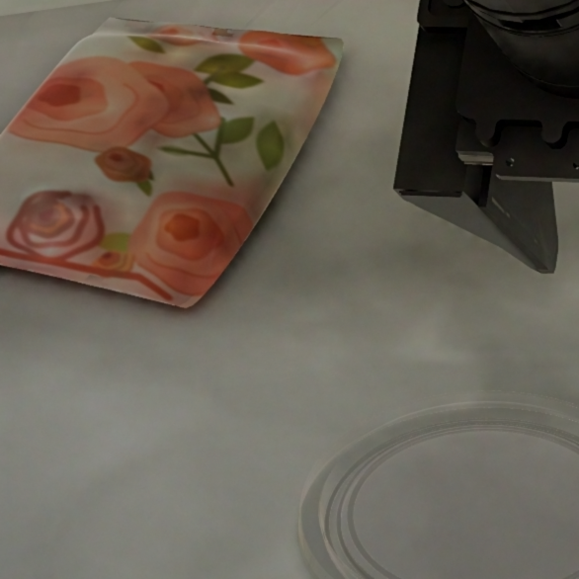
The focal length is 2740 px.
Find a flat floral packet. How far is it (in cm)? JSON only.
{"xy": [89, 161], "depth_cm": 96.8}
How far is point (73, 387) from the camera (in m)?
0.893
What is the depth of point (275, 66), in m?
1.026
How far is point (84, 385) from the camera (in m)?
0.894
